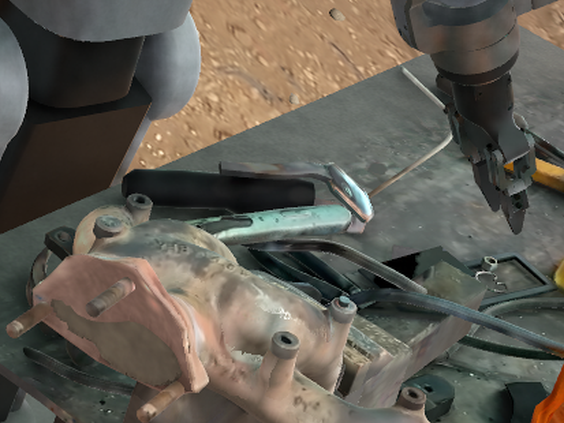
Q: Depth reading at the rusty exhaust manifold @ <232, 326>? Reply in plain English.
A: The camera is separated from the rusty exhaust manifold @ <232, 326> by 1.28 m.
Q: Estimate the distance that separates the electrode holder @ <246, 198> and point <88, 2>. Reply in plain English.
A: The distance separating the electrode holder @ <246, 198> and point <88, 2> is roughly 0.24 m.
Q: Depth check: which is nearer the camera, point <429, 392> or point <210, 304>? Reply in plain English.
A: The nearer to the camera, of point <429, 392> and point <210, 304>, is point <210, 304>.
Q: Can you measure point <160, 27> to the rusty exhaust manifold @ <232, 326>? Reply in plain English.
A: The real-world distance between point <160, 27> and the rusty exhaust manifold @ <232, 326> is approximately 0.71 m.
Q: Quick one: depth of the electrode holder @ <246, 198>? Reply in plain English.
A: The distance between the lens and the electrode holder @ <246, 198> is 1.92 m.
